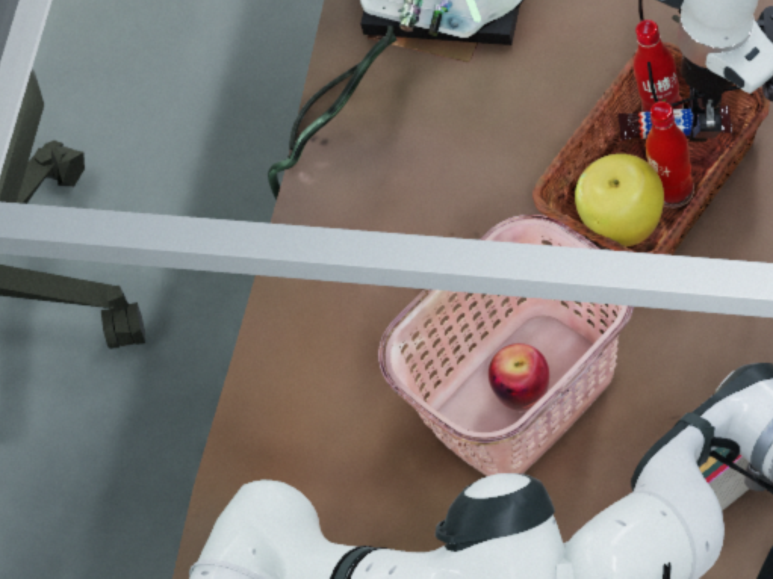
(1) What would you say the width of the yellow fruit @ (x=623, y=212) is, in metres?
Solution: 0.11
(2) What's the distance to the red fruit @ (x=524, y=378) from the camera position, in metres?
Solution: 4.25
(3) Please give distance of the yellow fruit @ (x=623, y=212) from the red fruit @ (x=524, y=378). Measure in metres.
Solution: 0.25
